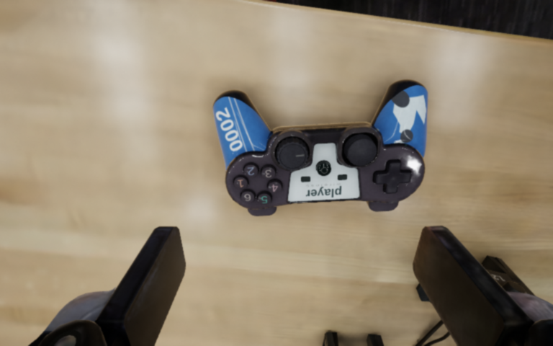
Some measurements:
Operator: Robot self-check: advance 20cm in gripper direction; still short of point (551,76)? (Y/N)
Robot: N
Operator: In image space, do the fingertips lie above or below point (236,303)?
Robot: above
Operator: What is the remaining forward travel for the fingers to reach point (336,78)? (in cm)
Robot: 13.0cm
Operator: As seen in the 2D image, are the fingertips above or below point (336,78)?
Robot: below
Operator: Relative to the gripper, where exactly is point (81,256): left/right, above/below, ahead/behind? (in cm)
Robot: 20.1cm left, then 13.0cm down, then 11.8cm forward
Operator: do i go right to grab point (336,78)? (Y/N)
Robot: Y
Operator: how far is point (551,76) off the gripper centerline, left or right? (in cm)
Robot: 20.2cm right
